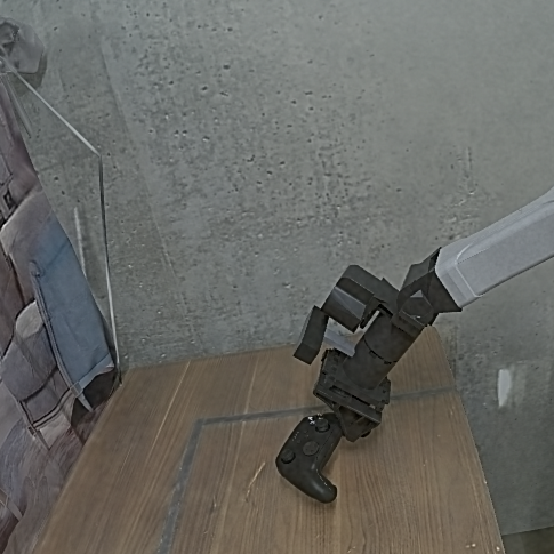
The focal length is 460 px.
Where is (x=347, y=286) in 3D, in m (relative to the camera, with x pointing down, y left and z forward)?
(0.010, -0.083, 0.541)

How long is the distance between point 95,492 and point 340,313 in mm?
552

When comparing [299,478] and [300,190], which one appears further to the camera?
[300,190]

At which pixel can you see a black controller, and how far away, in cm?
[308, 434], 62.7 cm

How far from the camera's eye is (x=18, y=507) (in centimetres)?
59.2

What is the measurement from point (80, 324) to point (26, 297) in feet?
0.451

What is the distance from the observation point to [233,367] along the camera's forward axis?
986 mm

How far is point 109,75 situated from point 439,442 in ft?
2.930

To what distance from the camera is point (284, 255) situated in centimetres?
93.6

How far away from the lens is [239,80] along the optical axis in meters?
0.801

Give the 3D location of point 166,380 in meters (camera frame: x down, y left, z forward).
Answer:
(0.229, 0.250, 0.999)

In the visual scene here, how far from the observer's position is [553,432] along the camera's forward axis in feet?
3.382

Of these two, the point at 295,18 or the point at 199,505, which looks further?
the point at 295,18

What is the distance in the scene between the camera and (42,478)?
0.722 m

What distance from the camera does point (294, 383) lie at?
885 millimetres

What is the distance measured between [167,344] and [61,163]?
0.485 meters

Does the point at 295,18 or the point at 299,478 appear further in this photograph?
the point at 295,18

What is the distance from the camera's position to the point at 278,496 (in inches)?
25.10
